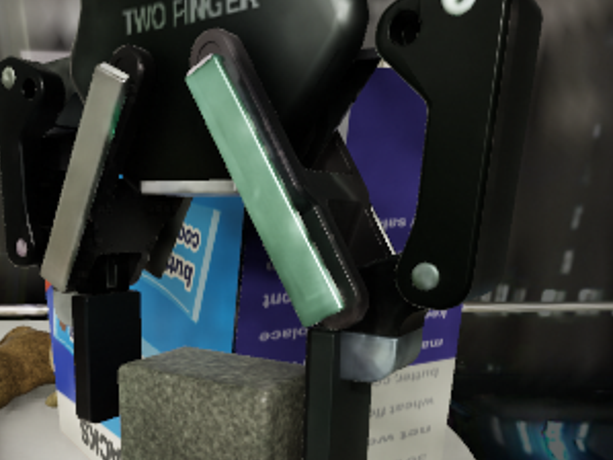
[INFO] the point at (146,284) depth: 31.5 cm
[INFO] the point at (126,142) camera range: 15.2 cm
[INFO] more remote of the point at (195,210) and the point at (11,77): the point at (195,210)
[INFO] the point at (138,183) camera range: 15.7 cm
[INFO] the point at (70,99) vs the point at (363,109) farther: the point at (363,109)
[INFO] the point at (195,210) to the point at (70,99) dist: 11.1 cm
